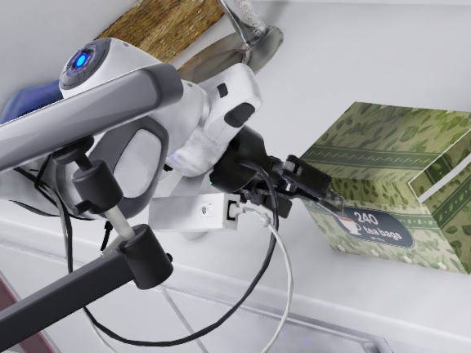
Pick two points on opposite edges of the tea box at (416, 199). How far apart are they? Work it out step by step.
Real size: about 17.7 cm
Opposite edges: (411, 264), (425, 108)
Size in the image = sqrt((425 - 411)^2 + (264 - 108)^2) = 157 px
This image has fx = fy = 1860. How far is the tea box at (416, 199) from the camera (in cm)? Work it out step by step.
Distance from the camera = focal length * real size / size in the image = 1860 * 17.7 / 157 = 209.7 cm
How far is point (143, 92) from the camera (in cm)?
124.7
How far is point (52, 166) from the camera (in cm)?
188.6
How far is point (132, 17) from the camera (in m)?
3.153
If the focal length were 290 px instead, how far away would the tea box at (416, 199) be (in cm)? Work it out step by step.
Distance from the camera = focal length * real size / size in the image = 290 * 17.7 / 157 = 32.7 cm
